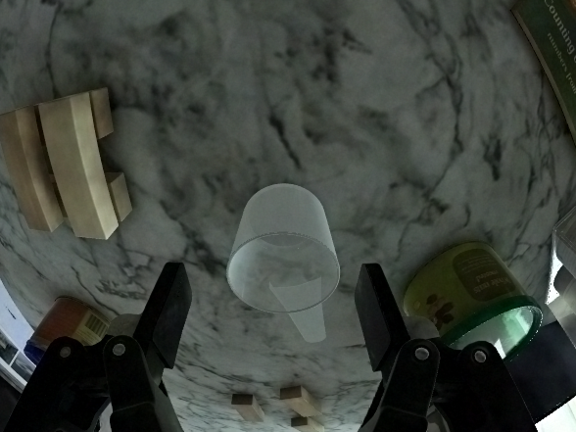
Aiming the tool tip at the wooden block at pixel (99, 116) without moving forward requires 8.7 cm to the left and 6.1 cm up.
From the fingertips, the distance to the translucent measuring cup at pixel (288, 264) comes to 4.0 cm.
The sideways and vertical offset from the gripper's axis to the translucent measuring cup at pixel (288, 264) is 0.8 cm to the right and 2.5 cm down.
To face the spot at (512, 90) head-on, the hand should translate 13.8 cm to the right and 8.1 cm up.
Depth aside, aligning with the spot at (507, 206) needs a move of 16.1 cm to the right and 0.5 cm up.
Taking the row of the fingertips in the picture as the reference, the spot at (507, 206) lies above it.
